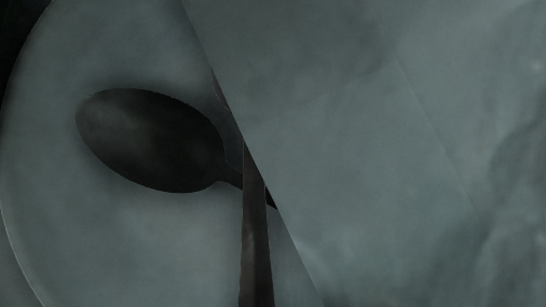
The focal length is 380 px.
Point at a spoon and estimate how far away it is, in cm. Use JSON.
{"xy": [160, 152], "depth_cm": 14.2}
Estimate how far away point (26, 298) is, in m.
0.147
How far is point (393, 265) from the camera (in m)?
0.103
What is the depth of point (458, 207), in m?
0.111
